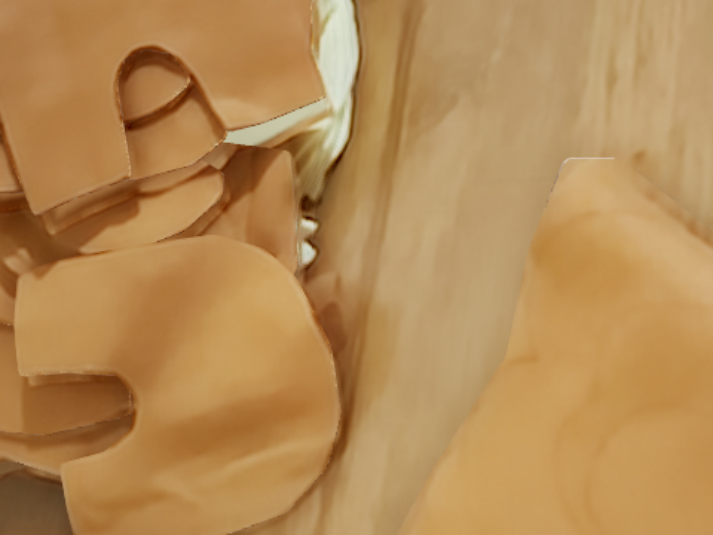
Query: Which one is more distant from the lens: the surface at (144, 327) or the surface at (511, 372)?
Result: surface at (144, 327)
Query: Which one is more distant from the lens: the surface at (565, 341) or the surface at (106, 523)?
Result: surface at (106, 523)
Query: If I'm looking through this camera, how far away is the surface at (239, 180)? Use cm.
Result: 35.8
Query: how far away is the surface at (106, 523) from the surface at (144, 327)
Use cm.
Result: 6.9
